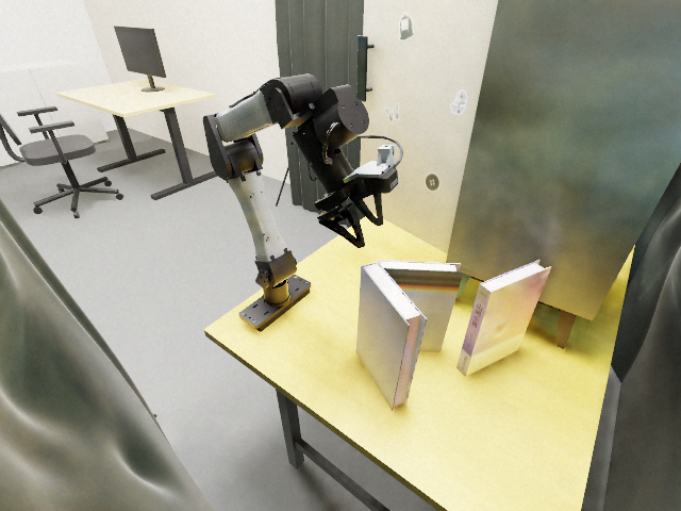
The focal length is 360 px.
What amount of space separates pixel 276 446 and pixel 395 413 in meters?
0.889

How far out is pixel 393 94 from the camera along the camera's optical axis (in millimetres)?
853

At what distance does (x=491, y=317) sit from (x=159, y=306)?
74.13 inches

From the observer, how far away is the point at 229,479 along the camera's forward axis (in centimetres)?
130.3

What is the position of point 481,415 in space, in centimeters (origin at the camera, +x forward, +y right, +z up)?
(69.9, 27.1, -30.8)

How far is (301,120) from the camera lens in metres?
0.572

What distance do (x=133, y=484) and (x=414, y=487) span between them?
17.28 inches

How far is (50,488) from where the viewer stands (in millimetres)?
372

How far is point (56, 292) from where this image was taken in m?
0.832

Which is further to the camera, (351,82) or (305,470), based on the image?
(351,82)

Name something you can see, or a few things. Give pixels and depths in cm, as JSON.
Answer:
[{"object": "book", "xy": [385, 309], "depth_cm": 62.3}]

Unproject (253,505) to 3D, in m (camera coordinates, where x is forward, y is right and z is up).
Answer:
(1.237, -0.295, -0.850)

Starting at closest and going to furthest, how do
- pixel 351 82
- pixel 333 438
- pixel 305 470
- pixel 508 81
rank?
pixel 508 81 → pixel 305 470 → pixel 333 438 → pixel 351 82

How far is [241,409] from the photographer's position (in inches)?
60.00

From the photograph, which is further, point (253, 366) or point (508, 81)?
point (253, 366)

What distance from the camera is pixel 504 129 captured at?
2.178 ft

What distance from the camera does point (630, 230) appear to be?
2.044 feet

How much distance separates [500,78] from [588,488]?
1.422 metres
